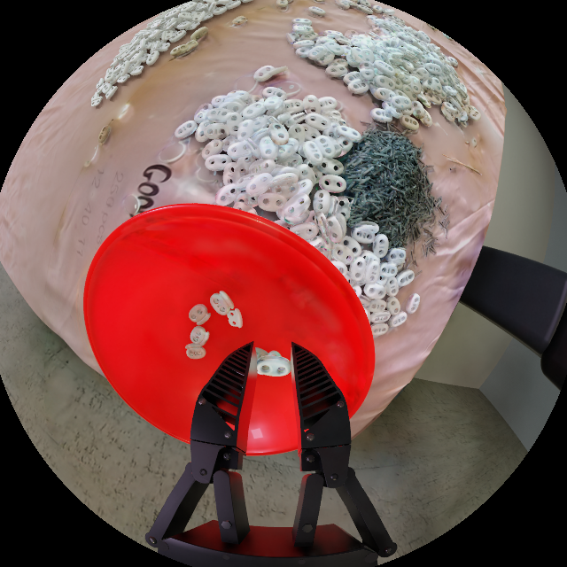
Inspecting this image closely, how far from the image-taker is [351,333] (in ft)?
0.465

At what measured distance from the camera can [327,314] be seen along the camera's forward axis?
161mm

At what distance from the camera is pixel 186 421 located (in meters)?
0.188

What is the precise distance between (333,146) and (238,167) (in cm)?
8.0

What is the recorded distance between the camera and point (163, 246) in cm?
13.9

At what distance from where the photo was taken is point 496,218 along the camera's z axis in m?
0.811

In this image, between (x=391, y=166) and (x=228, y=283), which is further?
(x=228, y=283)

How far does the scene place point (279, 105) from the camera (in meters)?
0.126

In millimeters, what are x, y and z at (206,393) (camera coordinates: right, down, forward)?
(-40, 57, 91)

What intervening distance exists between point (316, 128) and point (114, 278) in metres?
0.212

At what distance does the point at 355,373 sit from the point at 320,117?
217 mm

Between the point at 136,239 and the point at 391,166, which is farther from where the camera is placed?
the point at 391,166

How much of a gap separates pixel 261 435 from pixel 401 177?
0.300 meters

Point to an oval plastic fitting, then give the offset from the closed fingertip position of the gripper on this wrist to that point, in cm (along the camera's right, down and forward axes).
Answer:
(264, 367), offset (-0.7, 1.1, 0.5)

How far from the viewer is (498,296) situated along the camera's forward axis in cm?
28.8

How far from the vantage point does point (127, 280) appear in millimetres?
144

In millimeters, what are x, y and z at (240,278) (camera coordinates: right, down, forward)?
(-39, -4, 182)

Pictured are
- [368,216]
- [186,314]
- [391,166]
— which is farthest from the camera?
[186,314]
